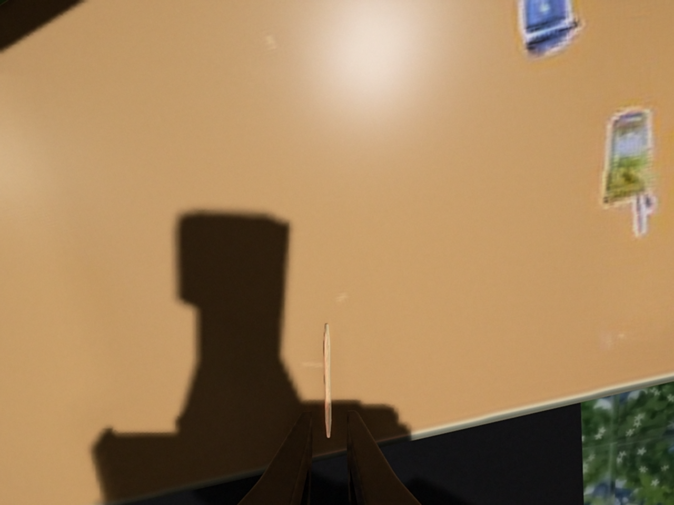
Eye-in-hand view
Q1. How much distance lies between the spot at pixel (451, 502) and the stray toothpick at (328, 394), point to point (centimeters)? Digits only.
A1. 32.5

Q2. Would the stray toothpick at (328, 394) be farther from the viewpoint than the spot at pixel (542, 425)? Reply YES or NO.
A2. NO

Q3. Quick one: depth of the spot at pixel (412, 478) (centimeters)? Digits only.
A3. 29.3

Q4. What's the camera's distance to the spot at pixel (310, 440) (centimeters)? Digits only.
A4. 8.8

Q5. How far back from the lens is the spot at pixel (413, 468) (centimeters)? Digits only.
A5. 29.0

